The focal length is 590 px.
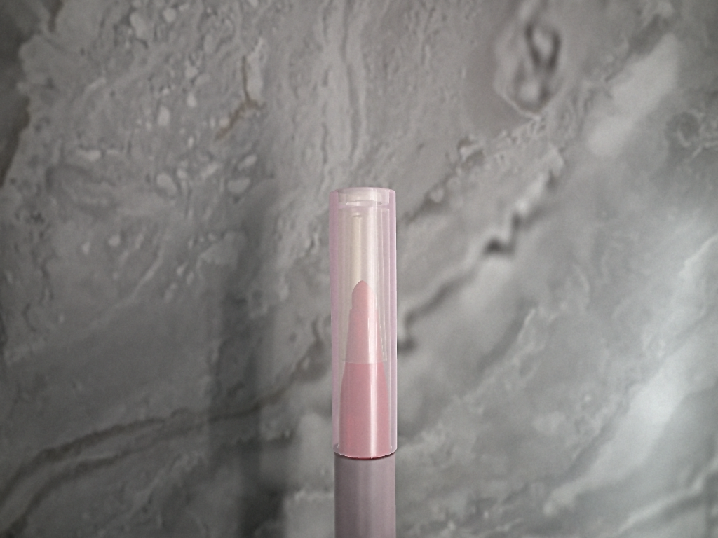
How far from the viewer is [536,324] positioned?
0.451ft

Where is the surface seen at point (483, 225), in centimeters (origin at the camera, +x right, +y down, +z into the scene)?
(2.9, -1.0, 13.8)

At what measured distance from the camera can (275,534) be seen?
136 mm

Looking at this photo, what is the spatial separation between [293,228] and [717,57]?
0.355ft

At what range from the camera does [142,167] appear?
13.7 centimetres

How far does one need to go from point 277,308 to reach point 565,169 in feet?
0.247

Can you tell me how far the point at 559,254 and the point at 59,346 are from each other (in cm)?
11.9

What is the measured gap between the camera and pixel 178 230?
0.137 metres

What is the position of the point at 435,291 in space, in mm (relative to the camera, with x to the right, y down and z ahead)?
(18, 5, 137)

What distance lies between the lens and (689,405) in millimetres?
137

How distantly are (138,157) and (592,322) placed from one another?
0.113 m

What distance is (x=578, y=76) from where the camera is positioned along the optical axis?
13.8 centimetres

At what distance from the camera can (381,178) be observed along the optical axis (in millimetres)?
138

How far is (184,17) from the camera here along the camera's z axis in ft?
0.452
